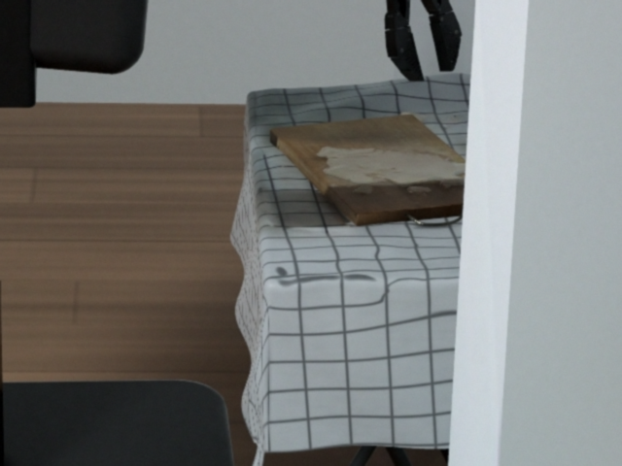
Q: Distance of point 104,401 from the lens?
A: 3.4 m
Q: What's the depth of point 164,397 in this frame?
A: 3.4 m
Q: Please compute the straight-line distance between point 19,22 and the wooden board @ 350,132.
A: 0.5 m
Q: what is distance between the white dough sheet @ 396,163 and point 45,8
A: 0.5 m
Q: From point 330,172, how far is point 104,401?
A: 0.6 m
